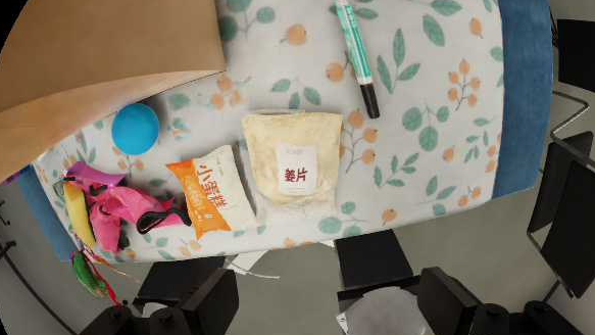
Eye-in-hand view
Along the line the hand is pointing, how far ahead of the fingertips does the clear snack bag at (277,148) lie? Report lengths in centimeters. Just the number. 15.2
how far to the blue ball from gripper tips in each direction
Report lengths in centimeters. 20.6 left, then 10.0 up, then 10.1 forward
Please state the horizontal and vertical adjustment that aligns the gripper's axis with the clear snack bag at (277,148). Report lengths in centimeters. 5.0 left, then 6.9 up
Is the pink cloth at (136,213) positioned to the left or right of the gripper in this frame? left
